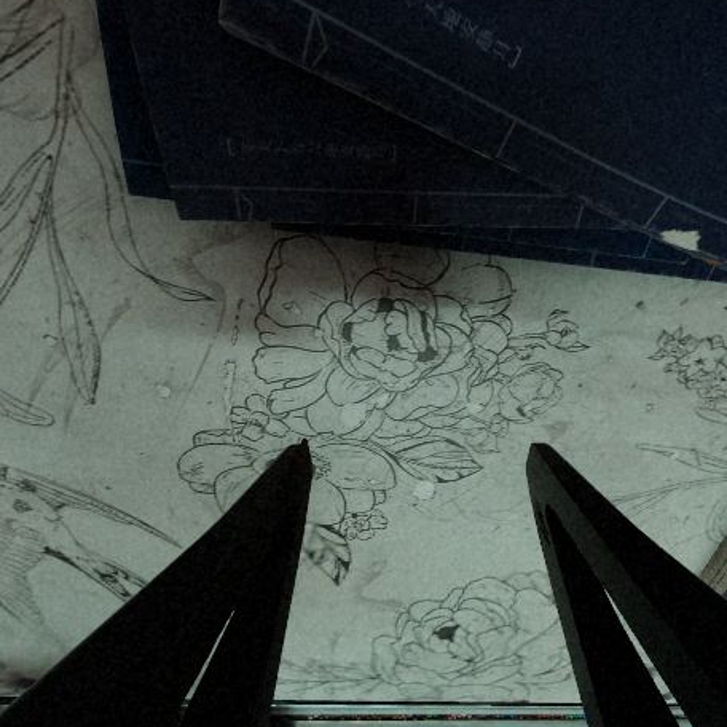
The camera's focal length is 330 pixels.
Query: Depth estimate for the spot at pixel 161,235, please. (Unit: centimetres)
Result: 12.1 centimeters
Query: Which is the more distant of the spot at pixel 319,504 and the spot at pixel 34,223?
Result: the spot at pixel 319,504
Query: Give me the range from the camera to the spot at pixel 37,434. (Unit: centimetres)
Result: 16.4 centimeters
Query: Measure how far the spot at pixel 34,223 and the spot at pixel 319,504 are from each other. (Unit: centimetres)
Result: 16.2 centimeters
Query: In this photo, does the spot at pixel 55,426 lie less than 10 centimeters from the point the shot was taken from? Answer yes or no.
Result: no
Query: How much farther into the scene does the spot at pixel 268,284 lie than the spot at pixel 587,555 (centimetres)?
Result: 5.9 centimeters
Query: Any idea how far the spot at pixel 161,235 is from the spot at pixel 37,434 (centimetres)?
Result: 10.7 centimeters
